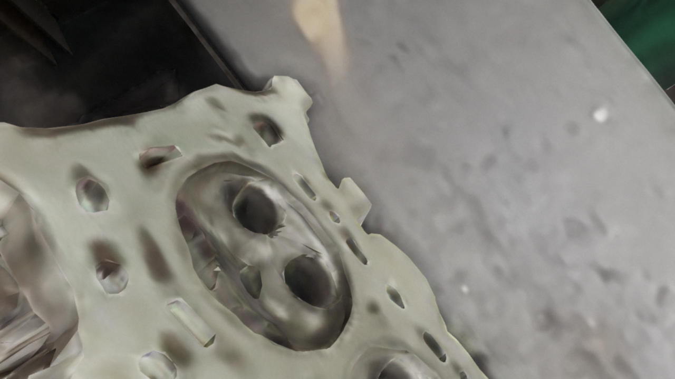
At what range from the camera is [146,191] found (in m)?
0.16

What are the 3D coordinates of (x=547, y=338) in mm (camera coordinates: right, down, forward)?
(101, 72, 279)

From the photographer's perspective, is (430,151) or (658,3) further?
(658,3)

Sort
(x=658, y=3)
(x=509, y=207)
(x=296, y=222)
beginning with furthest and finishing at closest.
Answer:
(x=658, y=3)
(x=509, y=207)
(x=296, y=222)

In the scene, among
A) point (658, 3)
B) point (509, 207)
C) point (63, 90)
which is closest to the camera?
point (509, 207)

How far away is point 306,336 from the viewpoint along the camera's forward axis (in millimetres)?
189

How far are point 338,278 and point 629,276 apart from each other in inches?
6.37

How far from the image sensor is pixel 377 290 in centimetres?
21.8

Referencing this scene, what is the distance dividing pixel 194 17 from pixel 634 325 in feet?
0.87

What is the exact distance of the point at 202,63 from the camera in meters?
0.81

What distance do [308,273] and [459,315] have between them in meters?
0.10

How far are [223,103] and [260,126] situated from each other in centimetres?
2.2

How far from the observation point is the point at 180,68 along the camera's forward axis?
800mm

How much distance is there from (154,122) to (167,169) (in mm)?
19

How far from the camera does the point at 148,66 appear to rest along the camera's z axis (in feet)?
2.60

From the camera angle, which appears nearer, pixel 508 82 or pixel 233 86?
pixel 508 82

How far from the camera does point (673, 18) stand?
1.698ft

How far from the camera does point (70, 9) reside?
0.77m

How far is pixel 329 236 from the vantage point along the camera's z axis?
0.713 ft

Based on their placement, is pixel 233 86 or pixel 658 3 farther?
pixel 233 86

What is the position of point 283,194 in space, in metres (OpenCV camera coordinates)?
(-0.020, 0.002, 0.215)

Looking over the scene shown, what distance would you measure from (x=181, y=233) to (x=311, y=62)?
15.2 cm

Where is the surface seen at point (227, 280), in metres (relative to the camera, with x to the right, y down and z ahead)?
(-0.033, 0.028, 0.177)
